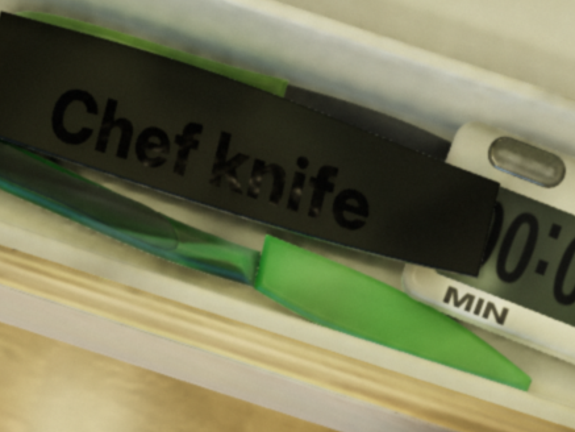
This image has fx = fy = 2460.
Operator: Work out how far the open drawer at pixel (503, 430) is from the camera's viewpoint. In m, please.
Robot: 0.70 metres
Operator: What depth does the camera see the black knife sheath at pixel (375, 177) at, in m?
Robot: 0.79 metres
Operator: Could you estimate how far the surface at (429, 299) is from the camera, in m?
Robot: 0.78 metres
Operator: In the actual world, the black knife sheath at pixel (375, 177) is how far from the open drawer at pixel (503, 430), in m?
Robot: 0.11 metres
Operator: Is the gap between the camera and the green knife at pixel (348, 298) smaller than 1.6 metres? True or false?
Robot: true
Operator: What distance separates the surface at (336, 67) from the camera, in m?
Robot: 0.79 metres
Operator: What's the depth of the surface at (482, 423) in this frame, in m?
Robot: 0.70 metres
